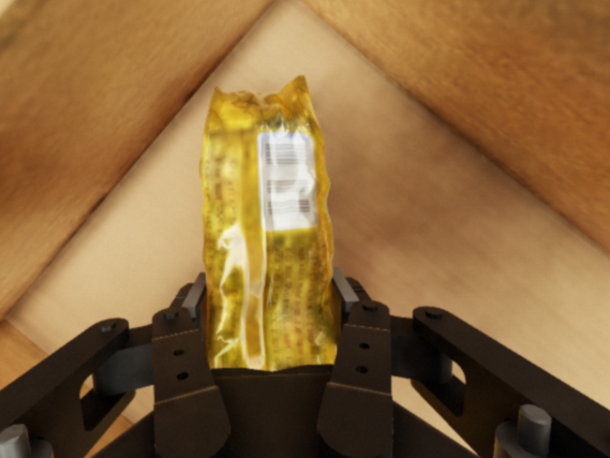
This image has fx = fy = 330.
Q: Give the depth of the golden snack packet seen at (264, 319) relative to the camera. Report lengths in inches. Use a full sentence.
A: From where the picture was taken, the golden snack packet seen at (264, 319) is about 4.9 inches away.
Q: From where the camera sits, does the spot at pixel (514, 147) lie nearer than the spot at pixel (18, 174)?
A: No
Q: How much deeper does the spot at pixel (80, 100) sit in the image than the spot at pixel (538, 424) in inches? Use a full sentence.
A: Along the depth axis, the spot at pixel (80, 100) lies beyond the spot at pixel (538, 424) by 1.5 inches.
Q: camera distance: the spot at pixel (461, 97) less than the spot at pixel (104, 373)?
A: No
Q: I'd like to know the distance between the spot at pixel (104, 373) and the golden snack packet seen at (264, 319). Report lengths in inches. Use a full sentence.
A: The distance from the spot at pixel (104, 373) to the golden snack packet seen at (264, 319) is 2.1 inches.
